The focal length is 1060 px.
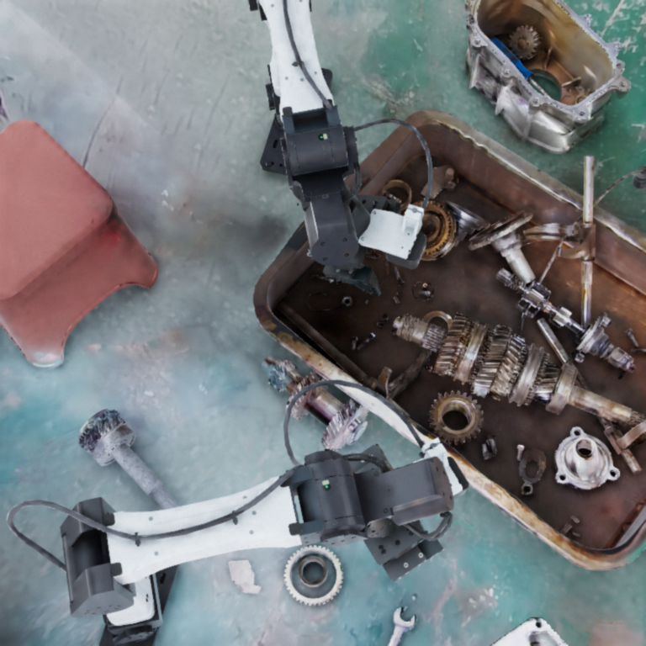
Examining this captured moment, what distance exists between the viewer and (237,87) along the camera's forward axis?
175.6 cm

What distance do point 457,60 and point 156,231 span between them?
22.48 inches

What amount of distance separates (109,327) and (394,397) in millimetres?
444

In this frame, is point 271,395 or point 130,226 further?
point 130,226

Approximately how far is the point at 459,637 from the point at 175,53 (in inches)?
40.97

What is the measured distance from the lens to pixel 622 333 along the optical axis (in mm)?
1564

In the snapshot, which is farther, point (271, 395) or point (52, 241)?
point (271, 395)

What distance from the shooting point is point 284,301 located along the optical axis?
1607 mm

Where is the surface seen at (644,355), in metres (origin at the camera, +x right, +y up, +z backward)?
(0.469, -0.047, -1.550)

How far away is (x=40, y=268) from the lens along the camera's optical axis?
140.2 cm

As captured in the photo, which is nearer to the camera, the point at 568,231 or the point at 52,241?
the point at 52,241

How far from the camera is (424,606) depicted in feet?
4.71

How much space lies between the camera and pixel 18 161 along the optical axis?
1.46 meters

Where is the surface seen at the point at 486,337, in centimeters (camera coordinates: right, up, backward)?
(22.7, -2.0, -147.6)

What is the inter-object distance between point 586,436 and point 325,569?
0.41 m

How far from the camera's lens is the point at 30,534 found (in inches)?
58.94

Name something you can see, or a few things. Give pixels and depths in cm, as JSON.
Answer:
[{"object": "steel gear shaft", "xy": [503, 368], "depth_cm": 146.2}, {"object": "flat metal ring", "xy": [526, 457], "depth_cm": 149.9}, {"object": "steel shift fork lever", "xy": [396, 389], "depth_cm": 153.4}]

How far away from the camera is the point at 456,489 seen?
1.16 meters
